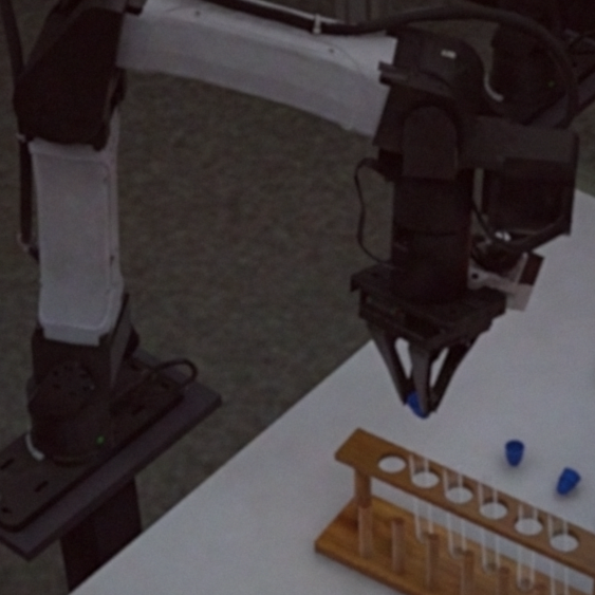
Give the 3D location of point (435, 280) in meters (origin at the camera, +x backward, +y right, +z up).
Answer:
(-1.421, 0.097, 0.012)

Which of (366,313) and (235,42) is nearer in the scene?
(235,42)

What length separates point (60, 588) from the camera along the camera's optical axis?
2336 millimetres

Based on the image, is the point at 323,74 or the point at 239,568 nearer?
the point at 323,74

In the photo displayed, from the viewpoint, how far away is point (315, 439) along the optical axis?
5.502ft

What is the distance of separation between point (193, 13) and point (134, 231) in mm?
1494

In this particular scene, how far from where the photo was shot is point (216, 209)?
2.845m

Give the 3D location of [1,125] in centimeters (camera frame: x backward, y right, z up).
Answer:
(-301.3, -43.8, 25.5)

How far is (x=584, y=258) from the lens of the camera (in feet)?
6.022

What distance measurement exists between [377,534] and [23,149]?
0.410m

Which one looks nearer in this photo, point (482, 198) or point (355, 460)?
point (482, 198)

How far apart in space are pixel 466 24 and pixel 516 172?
5.985 feet

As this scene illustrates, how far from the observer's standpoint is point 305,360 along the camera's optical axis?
2606mm

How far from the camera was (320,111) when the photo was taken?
135.7cm

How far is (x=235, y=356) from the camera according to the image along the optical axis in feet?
8.587

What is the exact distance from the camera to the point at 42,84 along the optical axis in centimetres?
135.7

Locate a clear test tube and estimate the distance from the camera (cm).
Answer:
[486, 500], 149.0 cm

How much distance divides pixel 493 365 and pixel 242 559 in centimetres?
29.9
